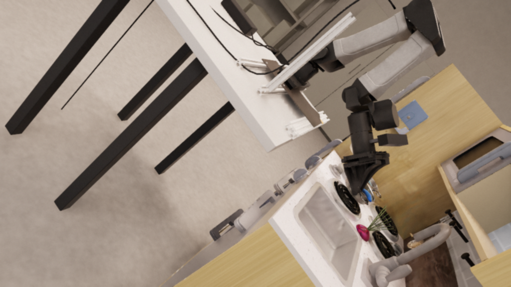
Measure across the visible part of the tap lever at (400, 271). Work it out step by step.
Real size: about 5.5 cm
Edge pixels: (386, 279), (410, 267)
Size in pixels = sqrt((410 - 386)^2 + (279 - 267)^2) = 27 px
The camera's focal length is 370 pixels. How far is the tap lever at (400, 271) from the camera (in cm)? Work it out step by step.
Depth = focal length * real size / size in pixels = 370 * 5.5 / 27 = 75.4 cm
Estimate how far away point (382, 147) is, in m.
1.216
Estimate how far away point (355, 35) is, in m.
0.999
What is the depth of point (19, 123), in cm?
104.3
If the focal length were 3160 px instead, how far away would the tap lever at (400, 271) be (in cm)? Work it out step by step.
Depth = focal length * real size / size in pixels = 3160 * 5.5 / 27 = 643.7 cm
